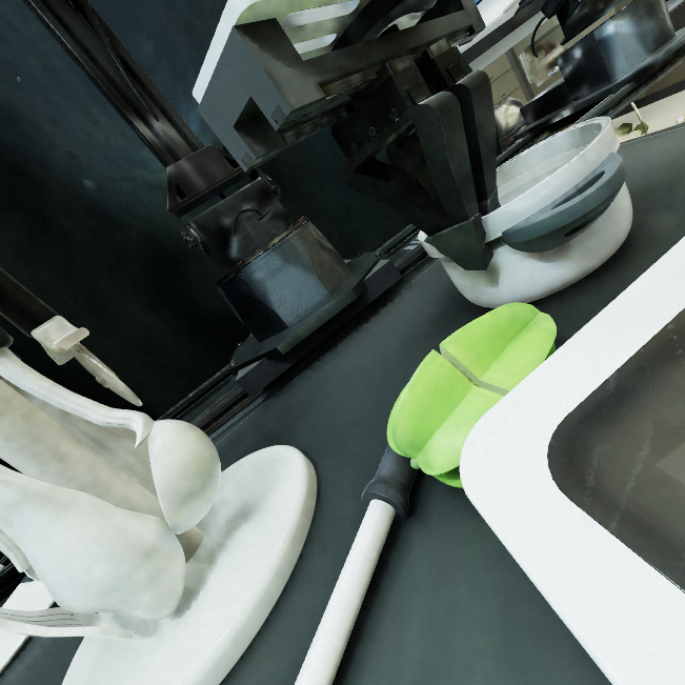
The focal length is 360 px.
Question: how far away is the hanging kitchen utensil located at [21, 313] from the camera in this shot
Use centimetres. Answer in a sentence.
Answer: The camera is 16.9 centimeters from the hanging kitchen utensil located at [21, 313].

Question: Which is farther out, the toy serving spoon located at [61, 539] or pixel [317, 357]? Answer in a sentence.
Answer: That's pixel [317, 357].

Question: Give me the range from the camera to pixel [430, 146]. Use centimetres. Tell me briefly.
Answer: Around 13.0 centimeters.

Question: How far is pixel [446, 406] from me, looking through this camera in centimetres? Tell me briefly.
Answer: About 11.5 centimeters from the camera.

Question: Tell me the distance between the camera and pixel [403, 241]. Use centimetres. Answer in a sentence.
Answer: The depth is 55.5 centimeters.

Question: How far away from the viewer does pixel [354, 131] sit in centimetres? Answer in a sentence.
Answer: It's roughly 14.4 centimeters from the lens.

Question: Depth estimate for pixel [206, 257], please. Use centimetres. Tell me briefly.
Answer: Around 58.4 centimeters.

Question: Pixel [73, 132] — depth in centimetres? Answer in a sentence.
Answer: I'd estimate 54.2 centimeters.

